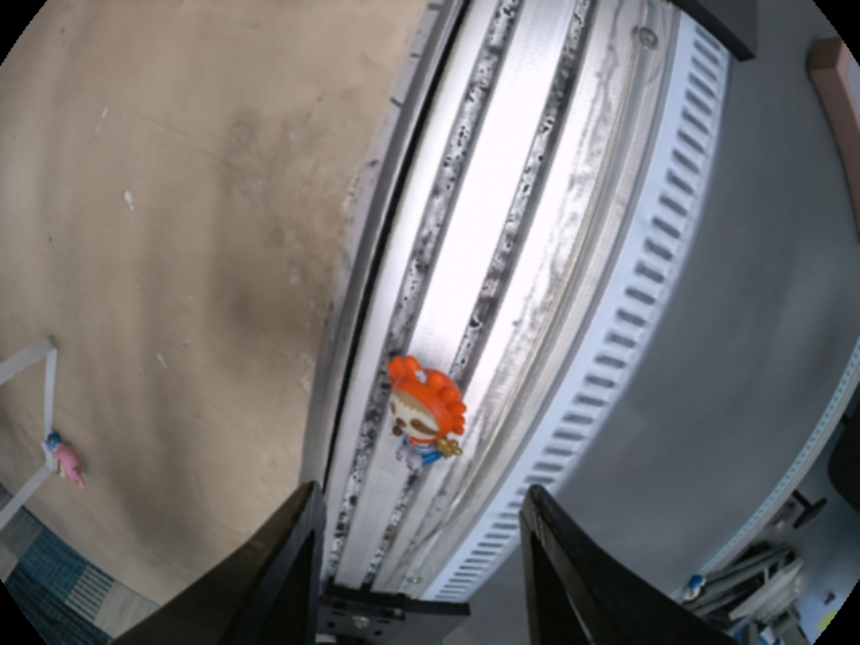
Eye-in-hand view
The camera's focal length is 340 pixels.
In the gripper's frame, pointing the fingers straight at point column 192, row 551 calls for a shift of 20.4cm left and 17.5cm down.
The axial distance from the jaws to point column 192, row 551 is 3.9cm.
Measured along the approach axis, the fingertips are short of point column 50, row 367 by 4.6cm.
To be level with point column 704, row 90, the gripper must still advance 7.3cm.
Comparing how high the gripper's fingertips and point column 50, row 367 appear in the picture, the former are lower.
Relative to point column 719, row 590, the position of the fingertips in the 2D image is higher.
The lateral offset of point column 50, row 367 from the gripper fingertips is 26.4cm left.
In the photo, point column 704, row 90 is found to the right of the gripper.
